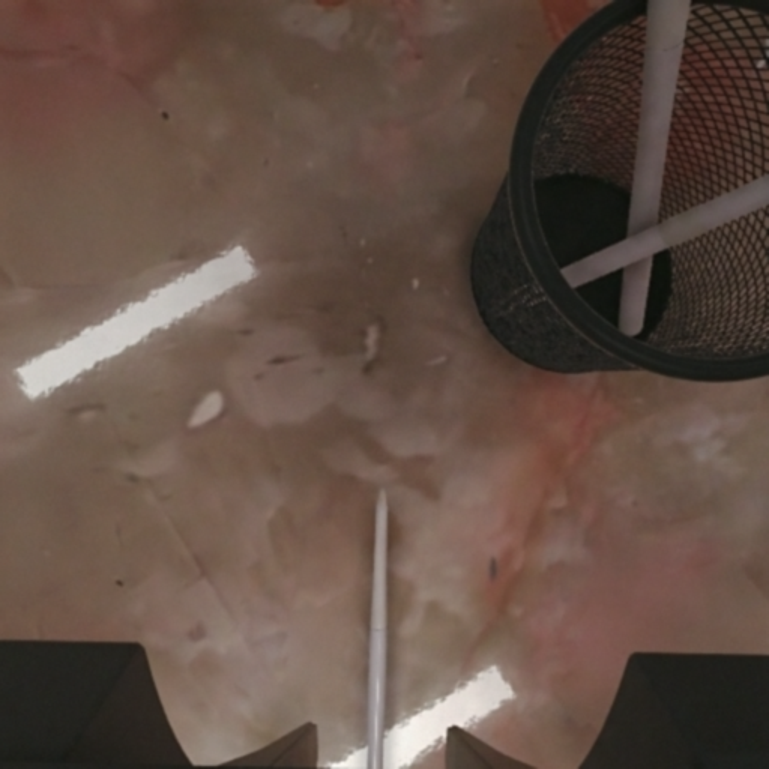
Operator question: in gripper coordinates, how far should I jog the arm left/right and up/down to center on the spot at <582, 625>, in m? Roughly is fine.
Right 0.08 m, then down 0.02 m
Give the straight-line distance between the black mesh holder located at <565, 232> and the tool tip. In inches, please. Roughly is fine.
7 in
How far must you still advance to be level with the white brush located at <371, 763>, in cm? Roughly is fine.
4 cm
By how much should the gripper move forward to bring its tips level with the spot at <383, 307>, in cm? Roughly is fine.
11 cm
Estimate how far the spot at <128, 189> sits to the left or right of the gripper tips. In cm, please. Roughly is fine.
Left 10 cm
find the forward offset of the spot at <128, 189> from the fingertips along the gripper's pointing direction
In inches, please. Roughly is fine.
5 in
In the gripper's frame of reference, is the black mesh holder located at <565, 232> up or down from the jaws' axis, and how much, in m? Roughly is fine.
Up 0.12 m
